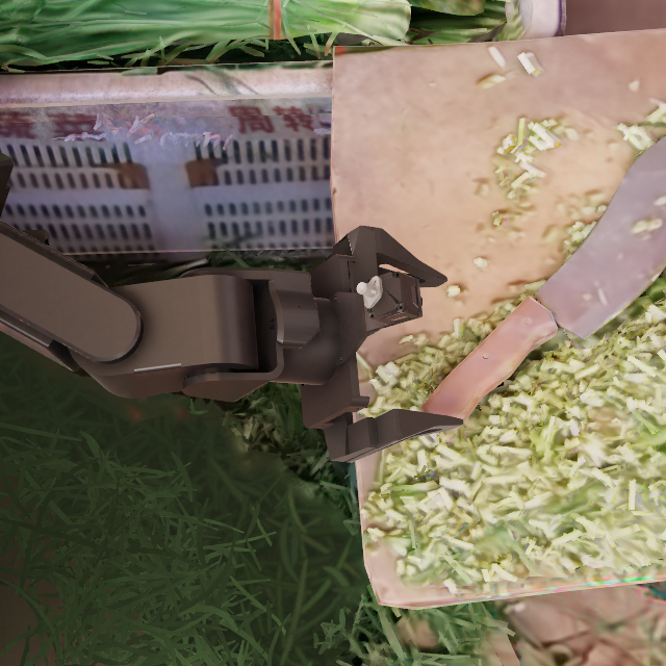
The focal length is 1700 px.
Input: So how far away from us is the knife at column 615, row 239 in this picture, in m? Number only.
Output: 1.24
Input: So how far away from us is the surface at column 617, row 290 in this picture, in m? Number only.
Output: 1.22
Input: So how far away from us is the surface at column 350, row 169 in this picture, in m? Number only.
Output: 1.29
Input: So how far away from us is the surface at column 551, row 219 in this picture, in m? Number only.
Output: 1.27
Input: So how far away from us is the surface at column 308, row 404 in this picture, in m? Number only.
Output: 1.12
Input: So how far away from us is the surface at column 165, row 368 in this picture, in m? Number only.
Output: 1.04
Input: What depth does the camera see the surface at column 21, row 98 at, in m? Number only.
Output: 1.35
